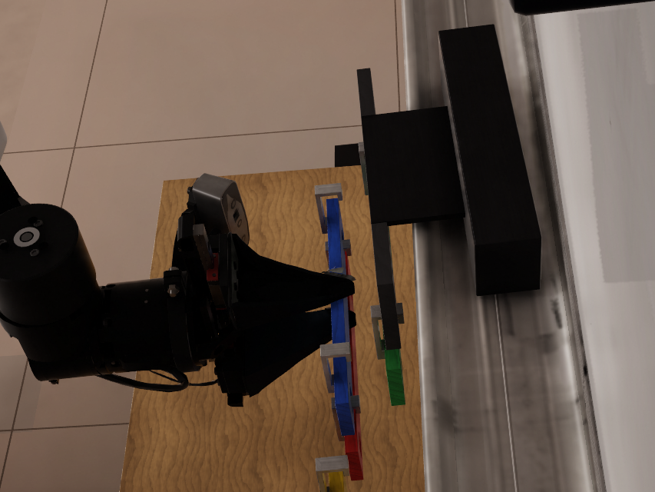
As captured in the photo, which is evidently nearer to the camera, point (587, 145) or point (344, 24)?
point (587, 145)

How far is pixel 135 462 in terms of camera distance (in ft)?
3.059

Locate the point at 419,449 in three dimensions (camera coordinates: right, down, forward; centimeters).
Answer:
(7.3, 16.1, 90.8)

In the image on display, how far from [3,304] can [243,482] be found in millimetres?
303

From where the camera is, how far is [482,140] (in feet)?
1.913

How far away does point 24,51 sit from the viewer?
232.9 centimetres

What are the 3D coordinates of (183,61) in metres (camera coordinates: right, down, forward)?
(-0.282, -0.360, 2.248)

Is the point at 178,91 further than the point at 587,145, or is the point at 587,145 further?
the point at 178,91

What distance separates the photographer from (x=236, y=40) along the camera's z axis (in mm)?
2270

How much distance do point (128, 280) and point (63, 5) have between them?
0.791 m

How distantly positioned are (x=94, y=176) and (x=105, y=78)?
10.43 inches

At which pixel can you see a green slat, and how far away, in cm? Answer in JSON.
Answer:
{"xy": [391, 372], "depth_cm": 61.8}

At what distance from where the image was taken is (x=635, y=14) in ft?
0.828

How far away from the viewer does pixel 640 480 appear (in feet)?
1.068

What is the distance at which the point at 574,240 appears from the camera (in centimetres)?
48.9

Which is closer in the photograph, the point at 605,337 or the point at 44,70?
the point at 605,337

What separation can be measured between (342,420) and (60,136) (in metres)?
1.587

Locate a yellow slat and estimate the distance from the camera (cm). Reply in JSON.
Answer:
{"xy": [337, 473], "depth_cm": 63.0}

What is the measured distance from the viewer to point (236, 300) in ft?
2.293

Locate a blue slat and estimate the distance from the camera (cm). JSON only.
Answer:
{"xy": [338, 318], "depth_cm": 70.0}
